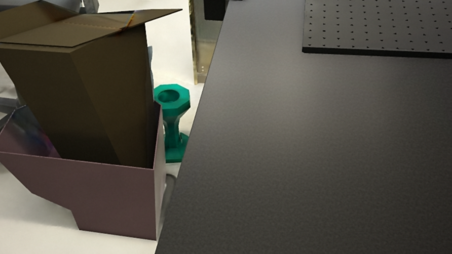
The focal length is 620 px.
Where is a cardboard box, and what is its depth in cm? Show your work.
Pixel: (88, 76)
Endpoints: (59, 155), (76, 12)
Size in the image = √((76 - 59)² + (155 - 12)²) = 144 px
True size ≈ 38.8 cm
Depth = focal length · true size / size in the image = 620 · 38.8 / 144 = 167.1 cm
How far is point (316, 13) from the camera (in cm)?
119.9
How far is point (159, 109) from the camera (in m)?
1.758
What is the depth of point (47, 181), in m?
1.644
